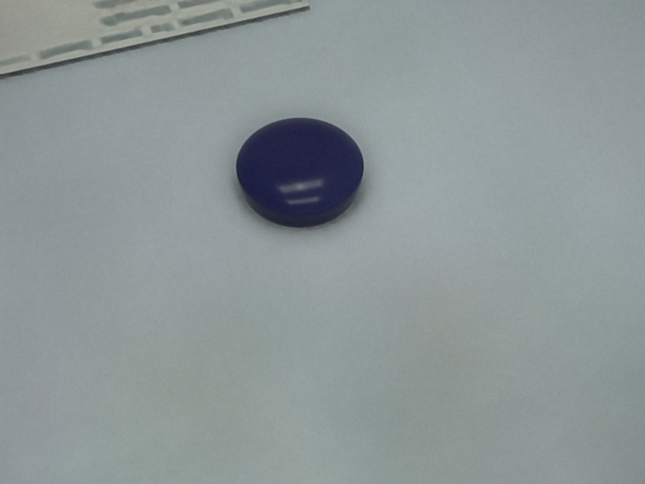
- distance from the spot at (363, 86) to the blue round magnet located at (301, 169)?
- About 1.7 inches
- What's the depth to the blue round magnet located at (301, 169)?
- About 12.4 inches
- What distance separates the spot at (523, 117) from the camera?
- About 13.4 inches
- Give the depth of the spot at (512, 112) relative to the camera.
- About 13.4 inches
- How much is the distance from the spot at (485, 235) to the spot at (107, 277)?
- About 3.4 inches
